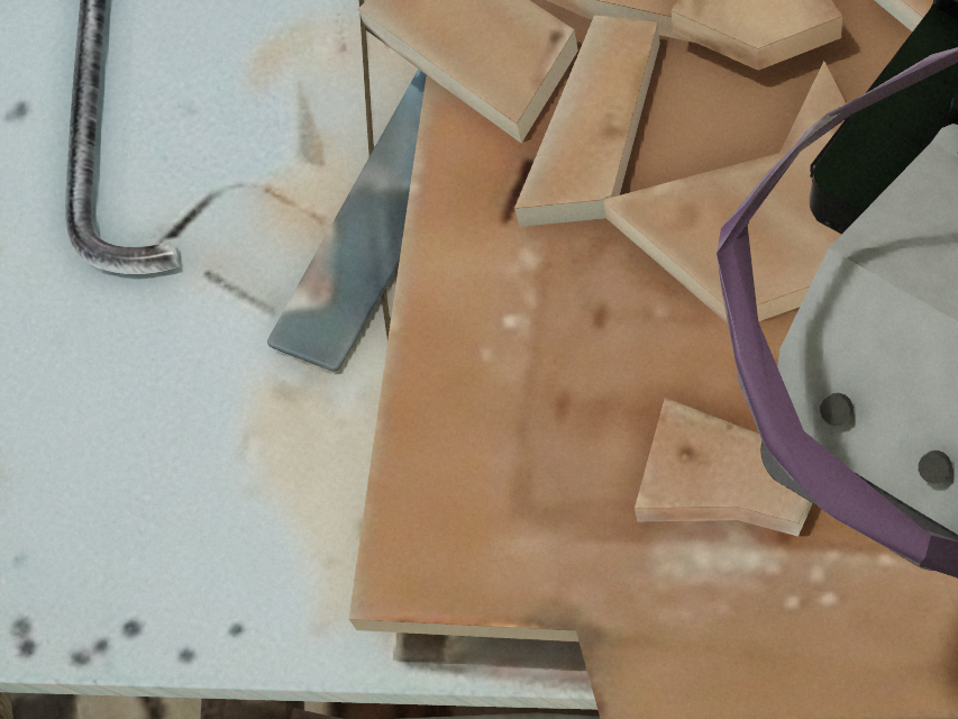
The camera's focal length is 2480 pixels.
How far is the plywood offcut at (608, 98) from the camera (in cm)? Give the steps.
Real span ≈ 5.9 cm
Opposite edges: (558, 222), (641, 20)
Span in pixels = √((641 − 558)² + (222 − 20)²) = 218 px
Depth = focal length × real span ÷ span in pixels = 2480 × 5.9 ÷ 218 = 67.1 cm
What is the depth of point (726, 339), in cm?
64.4
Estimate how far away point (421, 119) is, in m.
0.672
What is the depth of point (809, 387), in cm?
44.1
